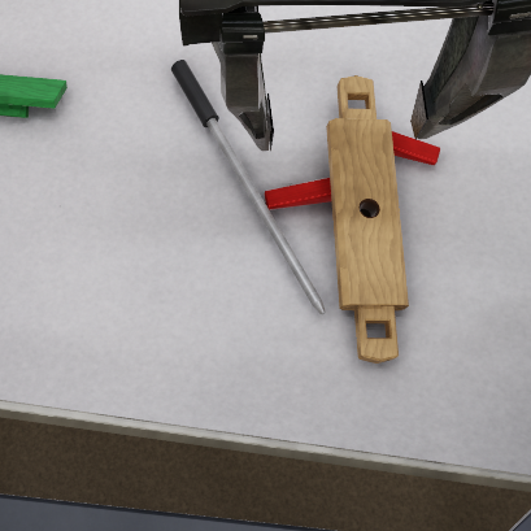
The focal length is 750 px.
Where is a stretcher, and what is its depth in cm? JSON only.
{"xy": [374, 269], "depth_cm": 40.4}
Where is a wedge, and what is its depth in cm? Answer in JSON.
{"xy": [284, 196], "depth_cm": 43.4}
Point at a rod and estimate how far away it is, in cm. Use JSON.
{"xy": [208, 120], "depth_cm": 45.3}
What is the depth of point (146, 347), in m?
0.414
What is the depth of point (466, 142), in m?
0.446
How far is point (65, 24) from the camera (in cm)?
49.8
